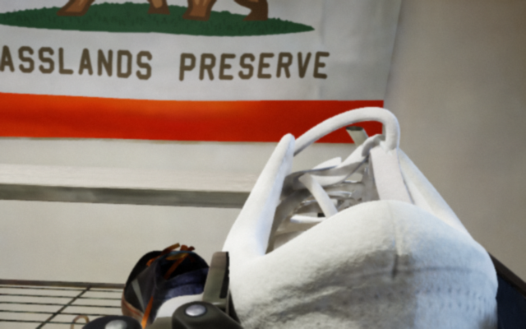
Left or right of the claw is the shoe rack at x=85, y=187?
Left
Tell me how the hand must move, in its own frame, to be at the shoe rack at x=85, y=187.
Left by 8.6 inches, down by 2.1 inches, forward by 11.4 inches
